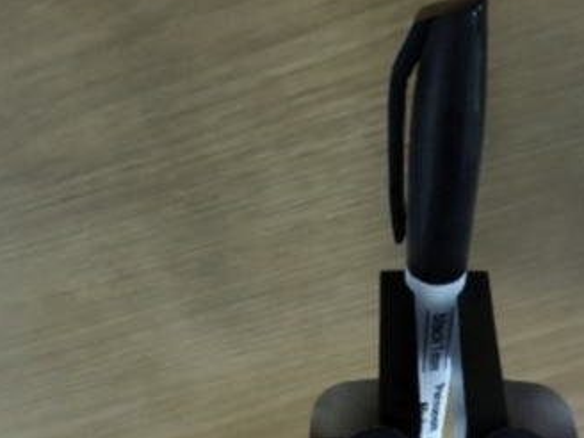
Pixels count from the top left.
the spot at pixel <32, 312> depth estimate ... 9.0 in
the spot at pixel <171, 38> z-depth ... 5.9 in
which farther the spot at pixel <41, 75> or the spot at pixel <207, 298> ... The spot at pixel <207, 298>
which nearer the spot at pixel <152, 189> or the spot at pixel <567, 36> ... The spot at pixel <567, 36>
